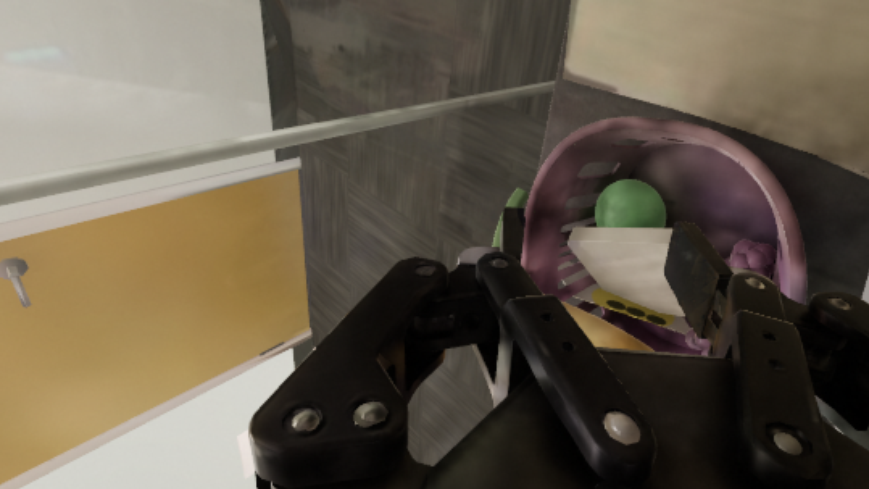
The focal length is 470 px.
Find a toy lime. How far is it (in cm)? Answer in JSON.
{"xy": [642, 207], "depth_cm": 30.6}
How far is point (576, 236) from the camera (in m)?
0.32
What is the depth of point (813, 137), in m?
0.27
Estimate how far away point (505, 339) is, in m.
0.10
